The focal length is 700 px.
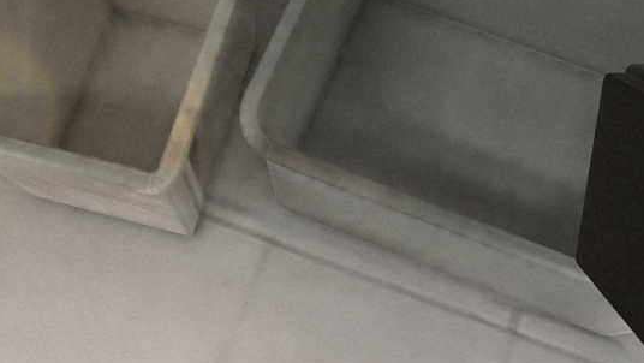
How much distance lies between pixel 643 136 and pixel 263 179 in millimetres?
793

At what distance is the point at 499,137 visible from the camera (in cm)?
89.2

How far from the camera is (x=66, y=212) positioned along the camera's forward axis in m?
0.845

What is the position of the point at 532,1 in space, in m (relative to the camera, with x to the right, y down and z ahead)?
(0.256, -0.218, 0.854)

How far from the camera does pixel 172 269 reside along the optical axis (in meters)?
0.827

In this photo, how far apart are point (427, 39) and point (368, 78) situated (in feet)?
0.327

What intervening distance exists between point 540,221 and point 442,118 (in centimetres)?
17.6

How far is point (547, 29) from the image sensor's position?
2.912 ft

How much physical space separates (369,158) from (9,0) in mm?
436

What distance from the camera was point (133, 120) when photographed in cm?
88.2

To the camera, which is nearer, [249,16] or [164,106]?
[249,16]

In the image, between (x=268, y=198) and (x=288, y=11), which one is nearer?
(x=288, y=11)

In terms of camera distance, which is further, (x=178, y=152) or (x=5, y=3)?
(x=5, y=3)

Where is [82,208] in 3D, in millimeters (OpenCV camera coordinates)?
(-289, 33, 847)

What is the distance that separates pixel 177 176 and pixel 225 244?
11.08 inches

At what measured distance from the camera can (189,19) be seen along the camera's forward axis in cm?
90.6

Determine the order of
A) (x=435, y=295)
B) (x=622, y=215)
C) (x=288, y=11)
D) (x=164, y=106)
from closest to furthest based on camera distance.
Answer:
(x=622, y=215), (x=288, y=11), (x=435, y=295), (x=164, y=106)

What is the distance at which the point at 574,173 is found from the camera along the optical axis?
880 millimetres

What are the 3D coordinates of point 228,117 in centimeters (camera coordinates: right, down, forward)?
(-11.5, -7.9, 86.6)

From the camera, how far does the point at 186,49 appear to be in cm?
91.6

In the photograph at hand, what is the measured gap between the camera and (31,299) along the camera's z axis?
81.0cm

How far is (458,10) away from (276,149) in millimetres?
421

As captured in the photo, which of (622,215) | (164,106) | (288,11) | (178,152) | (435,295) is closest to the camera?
(622,215)
